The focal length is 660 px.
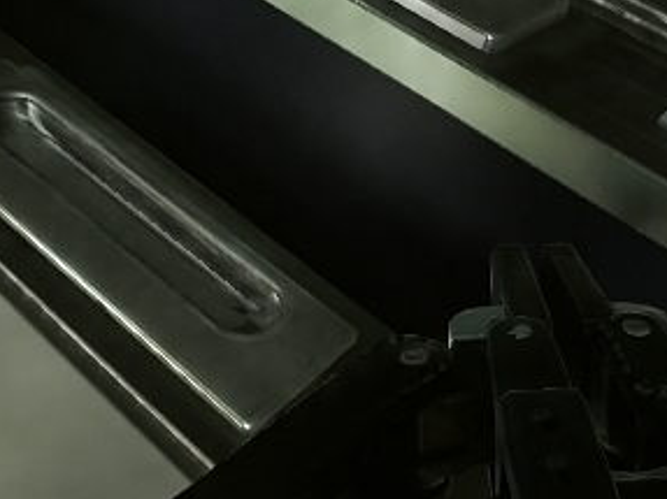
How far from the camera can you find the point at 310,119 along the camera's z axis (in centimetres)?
32.9

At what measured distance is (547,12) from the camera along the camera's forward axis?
0.614ft

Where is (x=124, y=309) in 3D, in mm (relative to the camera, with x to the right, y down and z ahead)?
(-62, 17, 226)

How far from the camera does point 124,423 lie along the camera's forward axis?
20.9cm

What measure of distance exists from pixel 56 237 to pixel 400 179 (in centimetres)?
13.9

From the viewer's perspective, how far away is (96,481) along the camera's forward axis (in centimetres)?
19.7

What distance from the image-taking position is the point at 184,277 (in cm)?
25.4

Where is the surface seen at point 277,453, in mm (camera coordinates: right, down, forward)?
(-6, 26, 93)

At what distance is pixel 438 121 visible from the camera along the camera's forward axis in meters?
0.275

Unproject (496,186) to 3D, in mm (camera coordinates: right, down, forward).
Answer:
(69, -27, 270)

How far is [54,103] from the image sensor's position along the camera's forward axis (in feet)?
0.957

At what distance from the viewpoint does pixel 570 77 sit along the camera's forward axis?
0.171m

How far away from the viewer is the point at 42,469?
19.8 centimetres
